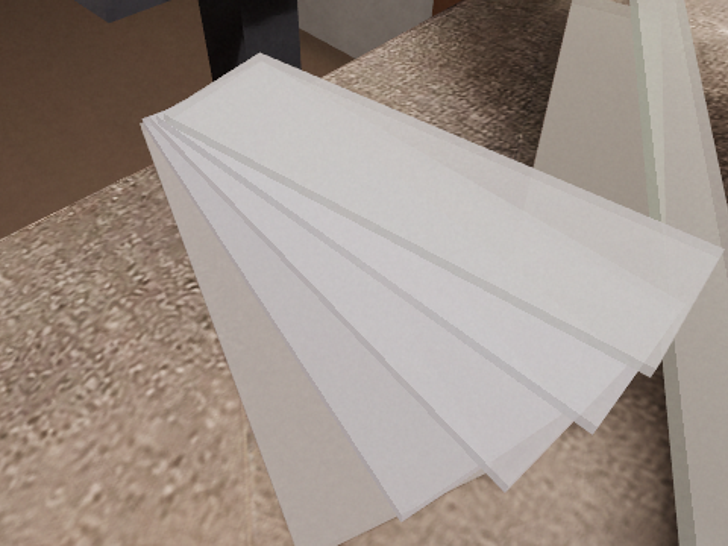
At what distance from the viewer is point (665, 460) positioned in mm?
132

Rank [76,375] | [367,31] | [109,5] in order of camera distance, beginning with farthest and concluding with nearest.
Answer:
[367,31] > [109,5] > [76,375]

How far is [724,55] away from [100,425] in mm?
262

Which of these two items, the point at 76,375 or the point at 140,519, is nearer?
the point at 140,519

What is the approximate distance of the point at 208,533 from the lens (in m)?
0.120

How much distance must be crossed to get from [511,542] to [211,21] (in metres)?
0.344

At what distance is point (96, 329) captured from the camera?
15.0cm

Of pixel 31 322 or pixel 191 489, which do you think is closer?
pixel 191 489

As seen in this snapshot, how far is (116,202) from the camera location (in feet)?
0.589

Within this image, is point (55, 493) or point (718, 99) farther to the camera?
point (718, 99)

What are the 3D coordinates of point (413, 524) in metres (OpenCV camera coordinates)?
(0.010, 0.050, 0.122)

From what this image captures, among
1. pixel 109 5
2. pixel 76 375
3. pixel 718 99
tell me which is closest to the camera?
pixel 76 375

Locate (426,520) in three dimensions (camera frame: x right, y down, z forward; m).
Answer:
(0.013, 0.050, 0.122)

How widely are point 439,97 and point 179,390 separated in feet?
0.455

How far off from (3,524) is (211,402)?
4.5cm

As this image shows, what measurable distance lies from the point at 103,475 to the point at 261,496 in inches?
1.30

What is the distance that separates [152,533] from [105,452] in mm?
21

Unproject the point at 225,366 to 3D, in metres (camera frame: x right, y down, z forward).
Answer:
(-0.033, 0.022, 0.144)

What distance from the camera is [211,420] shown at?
0.444 feet

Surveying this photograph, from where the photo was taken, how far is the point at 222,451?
0.131 meters

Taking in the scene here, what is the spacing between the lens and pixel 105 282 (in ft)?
0.525

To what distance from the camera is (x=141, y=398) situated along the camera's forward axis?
0.138m

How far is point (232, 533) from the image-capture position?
12.0 cm
